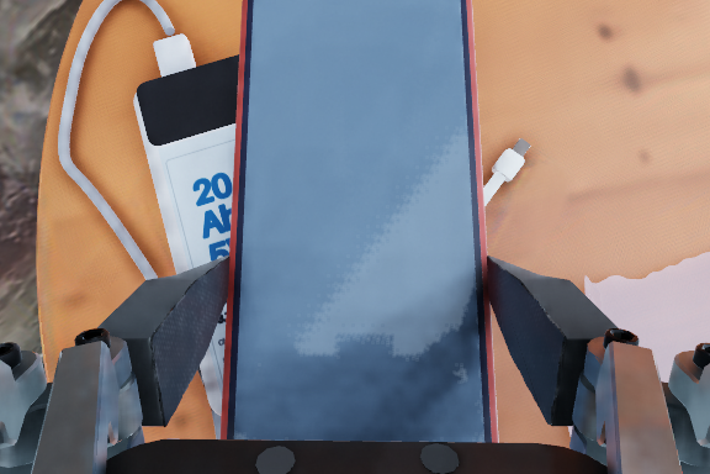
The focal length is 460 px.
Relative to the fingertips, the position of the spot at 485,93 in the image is higher.
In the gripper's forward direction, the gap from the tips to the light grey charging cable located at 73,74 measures 0.10 meters.
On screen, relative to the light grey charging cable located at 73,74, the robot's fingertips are lower.
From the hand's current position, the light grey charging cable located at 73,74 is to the left.
